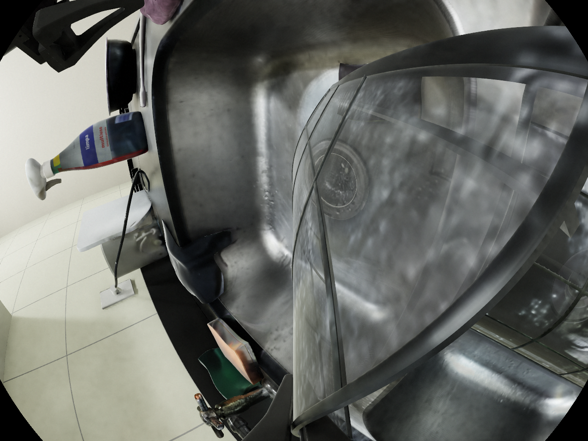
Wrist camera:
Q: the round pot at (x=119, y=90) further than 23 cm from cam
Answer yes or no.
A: Yes.
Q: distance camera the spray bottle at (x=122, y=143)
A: 30.9 cm.
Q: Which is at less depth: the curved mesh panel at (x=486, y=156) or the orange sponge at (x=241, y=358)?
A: The curved mesh panel.
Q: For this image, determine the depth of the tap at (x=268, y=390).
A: 26.3 cm.
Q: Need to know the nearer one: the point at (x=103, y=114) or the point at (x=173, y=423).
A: The point at (x=173, y=423).
